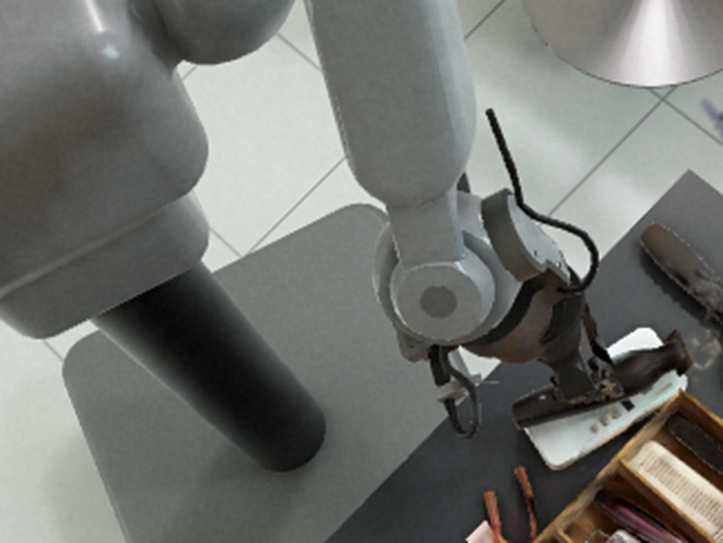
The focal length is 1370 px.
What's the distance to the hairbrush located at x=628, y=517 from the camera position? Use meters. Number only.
1.12
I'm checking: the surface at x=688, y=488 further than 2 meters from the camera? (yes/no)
No.
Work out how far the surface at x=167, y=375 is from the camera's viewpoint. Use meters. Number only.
1.53
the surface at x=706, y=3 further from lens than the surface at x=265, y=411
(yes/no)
Yes.
